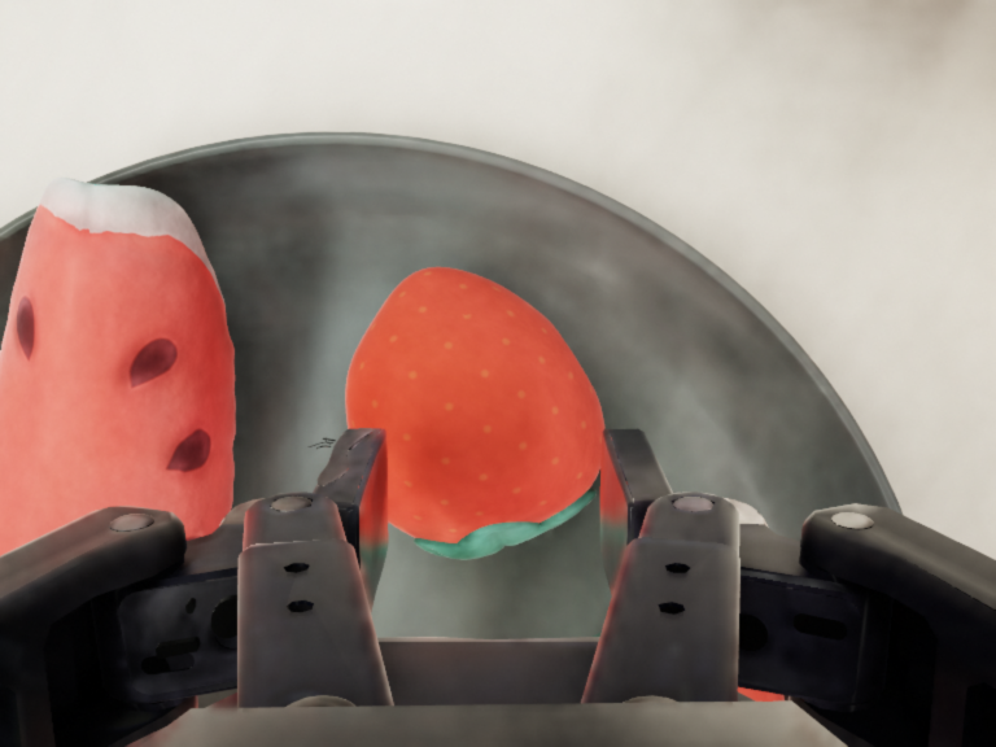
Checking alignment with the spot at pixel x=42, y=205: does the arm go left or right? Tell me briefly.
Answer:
Left!
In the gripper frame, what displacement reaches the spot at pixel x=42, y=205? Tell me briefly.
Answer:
Go 0.084 metres left, 0.044 metres up and 0.028 metres forward.
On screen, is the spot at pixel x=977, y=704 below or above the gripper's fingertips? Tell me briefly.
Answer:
In the picture, the spot at pixel x=977, y=704 is below the gripper's fingertips.
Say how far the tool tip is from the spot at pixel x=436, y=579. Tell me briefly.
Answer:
About 0.073 metres.
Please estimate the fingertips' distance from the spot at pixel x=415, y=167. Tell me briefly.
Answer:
Estimated at 0.074 metres.
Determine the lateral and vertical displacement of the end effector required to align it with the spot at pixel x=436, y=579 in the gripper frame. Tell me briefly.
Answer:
Shift 0.013 metres left and 0.044 metres down.
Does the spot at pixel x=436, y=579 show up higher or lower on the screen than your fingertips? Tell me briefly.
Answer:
The spot at pixel x=436, y=579 is lower in the image.
